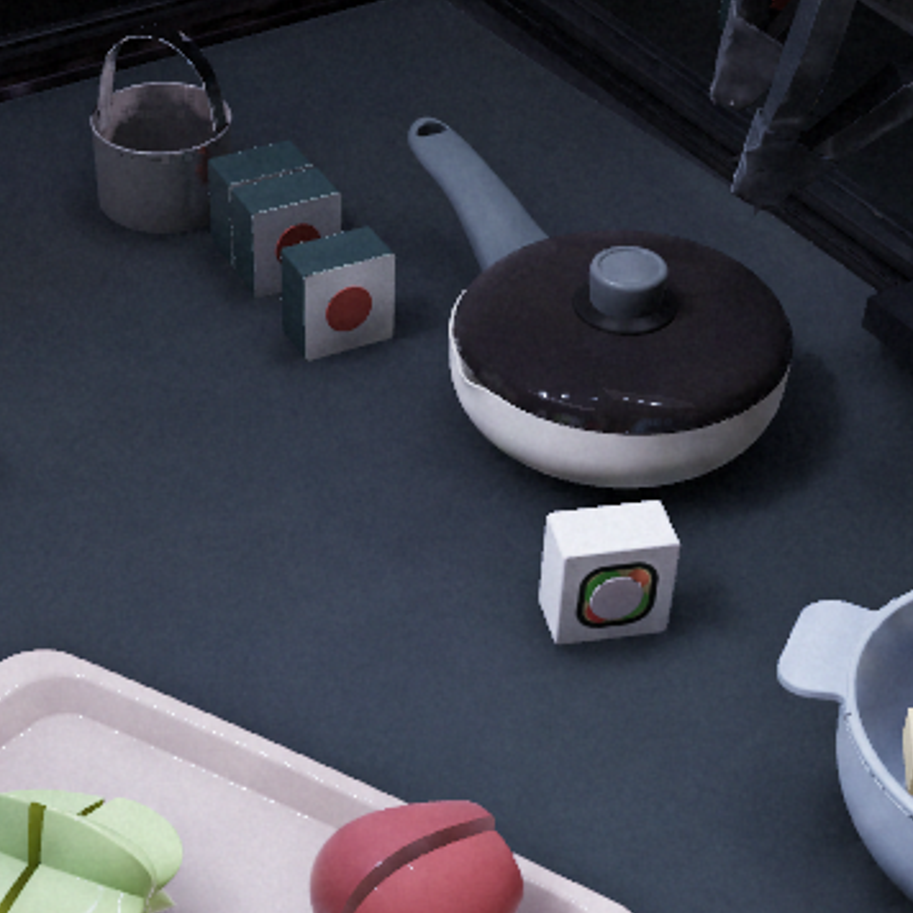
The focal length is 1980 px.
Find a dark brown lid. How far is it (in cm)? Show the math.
Position in the image: (709, 342)
Edge pixels: (453, 332), (791, 332)
Apparent size = 791 - 453 = 338 px
Physical size: about 11.2 cm
Distance = focal length * physical size / apparent size = 1980 * 11.2 / 338 = 65.6 cm
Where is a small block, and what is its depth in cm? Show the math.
Position in the image: (352, 301)
Edge pixels: (282, 307), (394, 278)
Apparent size = sqrt((394 - 282)^2 + (307 - 278)^2) = 116 px
Physical size: about 4.2 cm
Distance = focal length * physical size / apparent size = 1980 * 4.2 / 116 = 71.7 cm
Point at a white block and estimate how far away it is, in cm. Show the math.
Position in the image: (616, 544)
Edge pixels: (541, 580), (676, 564)
Apparent size = sqrt((676 - 541)^2 + (580 - 564)^2) = 136 px
Physical size: about 4.2 cm
Distance = focal length * physical size / apparent size = 1980 * 4.2 / 136 = 61.1 cm
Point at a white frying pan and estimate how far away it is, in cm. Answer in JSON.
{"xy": [706, 447], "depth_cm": 64.4}
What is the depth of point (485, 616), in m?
0.62
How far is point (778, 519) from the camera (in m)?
0.66
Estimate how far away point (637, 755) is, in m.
0.58
